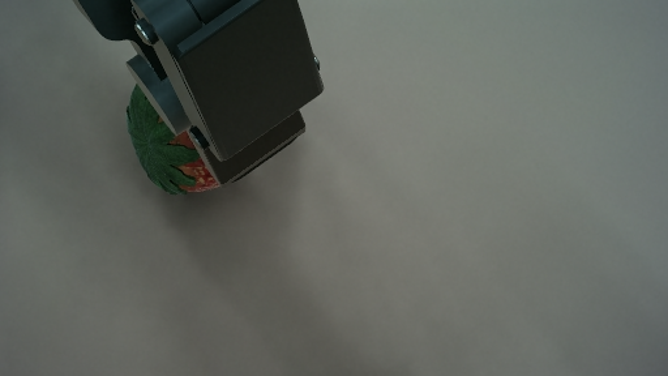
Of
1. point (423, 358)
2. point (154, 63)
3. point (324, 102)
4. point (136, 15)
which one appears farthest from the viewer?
point (324, 102)

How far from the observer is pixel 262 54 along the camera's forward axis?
0.373 metres

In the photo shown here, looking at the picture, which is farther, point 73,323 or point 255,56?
point 73,323

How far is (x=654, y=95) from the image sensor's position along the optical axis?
0.502 meters

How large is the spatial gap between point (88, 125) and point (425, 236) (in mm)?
94

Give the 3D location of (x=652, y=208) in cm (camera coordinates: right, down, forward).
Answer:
(7.3, 0.5, 48.9)

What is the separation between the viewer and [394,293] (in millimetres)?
492

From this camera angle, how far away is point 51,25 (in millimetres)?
549

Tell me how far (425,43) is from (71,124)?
9.1cm

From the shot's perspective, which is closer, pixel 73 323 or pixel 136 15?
pixel 136 15

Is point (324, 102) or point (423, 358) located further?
point (324, 102)

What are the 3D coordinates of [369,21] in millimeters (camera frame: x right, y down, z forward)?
(9, -41, 529)

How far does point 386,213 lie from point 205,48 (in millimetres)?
151

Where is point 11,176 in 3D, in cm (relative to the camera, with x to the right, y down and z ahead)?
(-8.0, -0.3, 53.0)

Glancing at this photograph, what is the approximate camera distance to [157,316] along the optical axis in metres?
0.503

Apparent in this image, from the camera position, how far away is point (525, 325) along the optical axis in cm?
48.2

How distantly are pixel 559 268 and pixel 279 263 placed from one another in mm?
66

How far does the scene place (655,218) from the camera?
19.18 inches

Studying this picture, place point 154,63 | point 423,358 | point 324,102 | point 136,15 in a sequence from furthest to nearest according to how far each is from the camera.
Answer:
point 324,102 > point 423,358 > point 154,63 > point 136,15

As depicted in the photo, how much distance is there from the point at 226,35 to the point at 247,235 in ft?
0.503

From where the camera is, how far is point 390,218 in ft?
1.646

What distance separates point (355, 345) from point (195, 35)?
149mm

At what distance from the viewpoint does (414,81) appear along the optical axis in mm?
518
